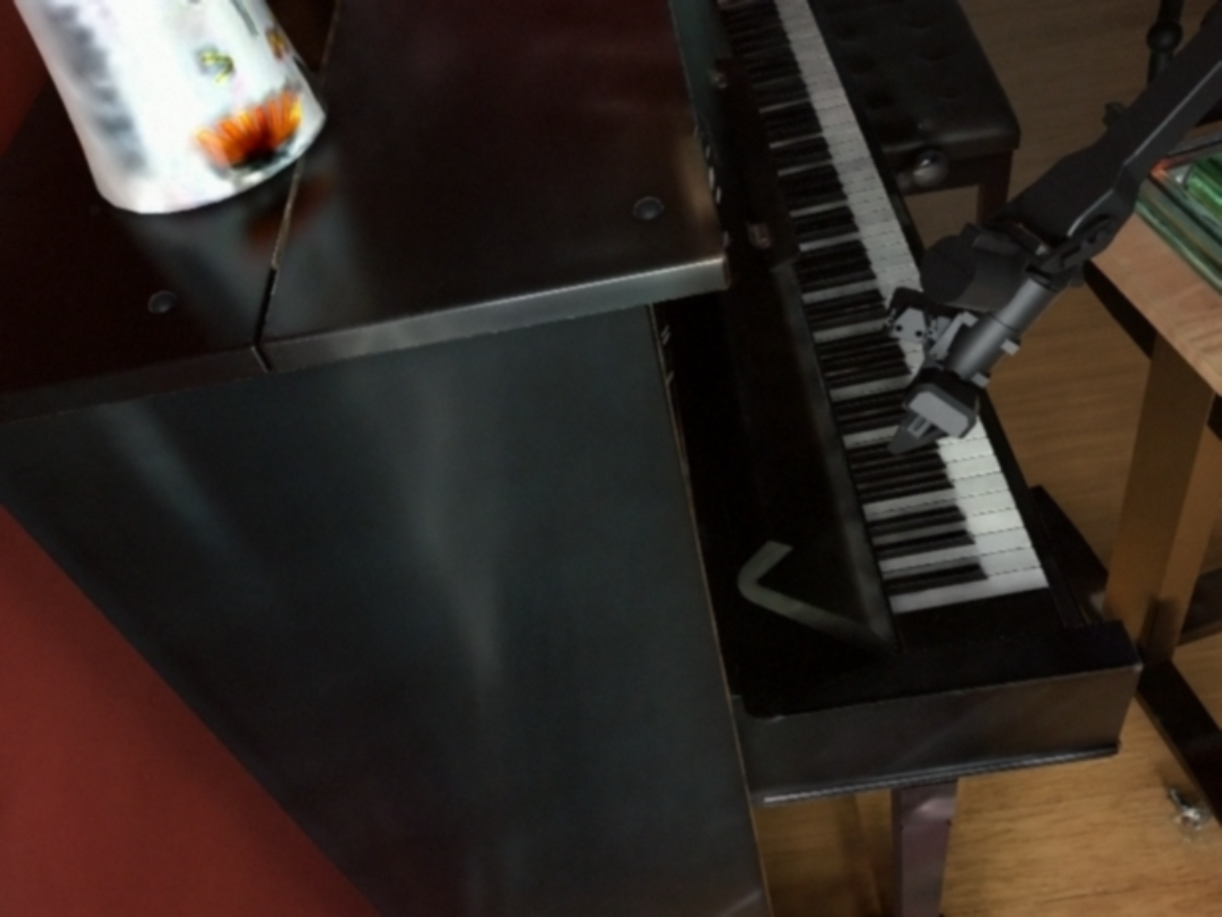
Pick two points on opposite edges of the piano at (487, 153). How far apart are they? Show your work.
Physical size ≈ 21.6 cm
Opposite edges: (297, 189), (695, 115)
Size in the image = √((695 − 297)² + (189 − 115)²) = 405 px
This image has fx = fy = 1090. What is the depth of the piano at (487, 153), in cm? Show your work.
Distance from the camera = focal length × physical size ÷ size in the image = 1090 × 21.6 ÷ 405 = 58.1 cm
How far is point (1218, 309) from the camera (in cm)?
117.9
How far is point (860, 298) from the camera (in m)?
1.269
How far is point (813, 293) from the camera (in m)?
1.307
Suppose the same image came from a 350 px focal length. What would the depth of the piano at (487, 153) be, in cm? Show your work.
Distance from the camera = focal length × physical size ÷ size in the image = 350 × 21.6 ÷ 405 = 18.7 cm
